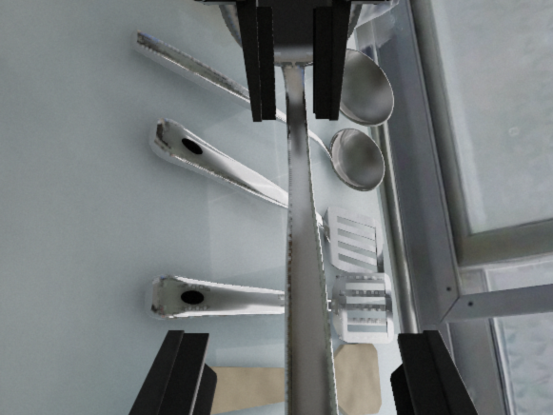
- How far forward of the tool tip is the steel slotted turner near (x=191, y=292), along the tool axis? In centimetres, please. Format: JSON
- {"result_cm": 9.7}
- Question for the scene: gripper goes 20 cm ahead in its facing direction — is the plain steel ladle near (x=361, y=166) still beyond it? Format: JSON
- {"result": true}
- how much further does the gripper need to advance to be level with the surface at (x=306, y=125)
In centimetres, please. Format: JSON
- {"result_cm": 12.7}
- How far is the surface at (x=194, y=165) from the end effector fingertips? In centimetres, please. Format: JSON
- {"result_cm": 18.1}
